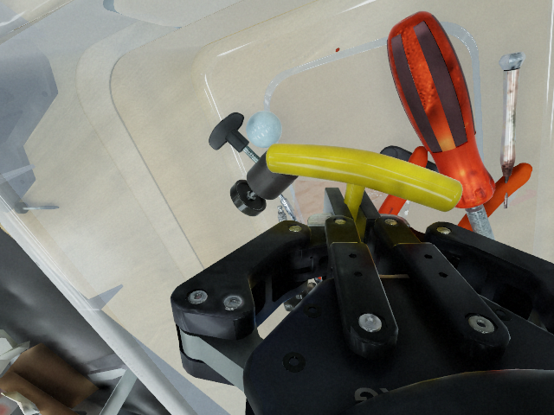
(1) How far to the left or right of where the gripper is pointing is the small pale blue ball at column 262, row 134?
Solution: Left: 4.5 centimeters
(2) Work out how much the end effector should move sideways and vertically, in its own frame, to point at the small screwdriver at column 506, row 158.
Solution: Right: 9.8 centimeters, then up: 1.8 centimeters
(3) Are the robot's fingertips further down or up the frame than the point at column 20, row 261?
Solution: Up
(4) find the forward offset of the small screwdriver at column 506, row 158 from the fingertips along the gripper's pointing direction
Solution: Approx. 2.6 centimeters
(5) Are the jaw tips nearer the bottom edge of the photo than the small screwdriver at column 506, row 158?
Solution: Yes
